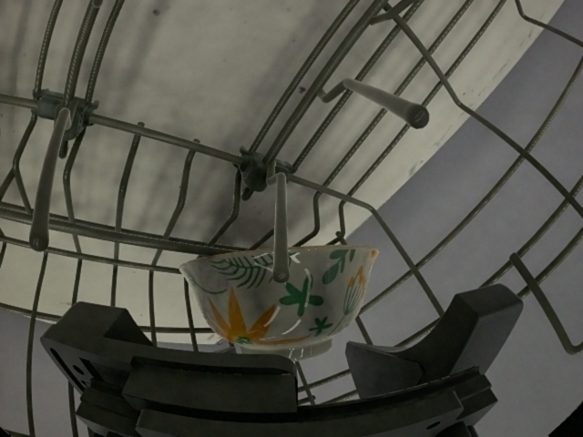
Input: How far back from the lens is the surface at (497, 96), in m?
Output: 0.20 m
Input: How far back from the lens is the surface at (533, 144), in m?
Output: 0.10 m
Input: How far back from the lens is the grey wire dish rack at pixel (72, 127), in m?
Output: 0.07 m
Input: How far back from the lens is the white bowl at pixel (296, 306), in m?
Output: 0.10 m
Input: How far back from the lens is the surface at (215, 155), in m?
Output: 0.12 m
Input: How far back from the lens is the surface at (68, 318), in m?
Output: 0.04 m
